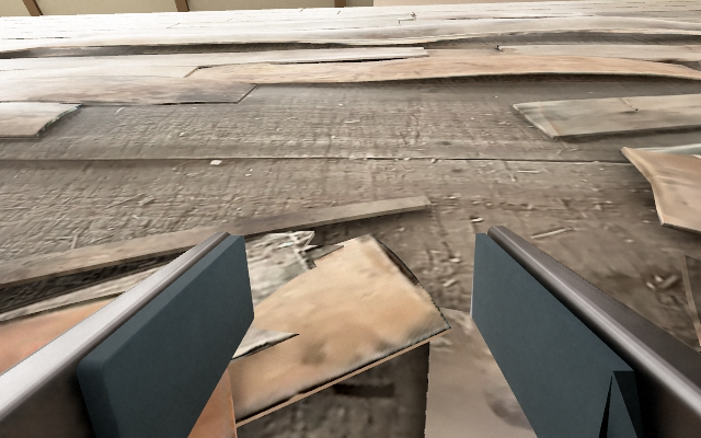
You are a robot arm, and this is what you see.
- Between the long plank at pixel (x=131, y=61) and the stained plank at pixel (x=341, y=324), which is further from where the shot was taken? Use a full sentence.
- Looking at the stained plank at pixel (x=341, y=324) and the long plank at pixel (x=131, y=61), the one further back is the long plank.
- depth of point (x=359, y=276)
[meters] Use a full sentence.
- The range from the camera to point (x=359, y=276) is 0.161 m.
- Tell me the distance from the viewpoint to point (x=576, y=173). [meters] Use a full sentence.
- Measured from the camera, point (x=576, y=173) is 0.266 m away.
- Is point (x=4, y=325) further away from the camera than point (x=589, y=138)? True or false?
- False
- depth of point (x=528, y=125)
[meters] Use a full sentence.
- The range from the camera to point (x=528, y=125) is 0.339 m.
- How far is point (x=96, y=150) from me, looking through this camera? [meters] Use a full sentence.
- By my estimate, point (x=96, y=150) is 0.325 m from the camera.
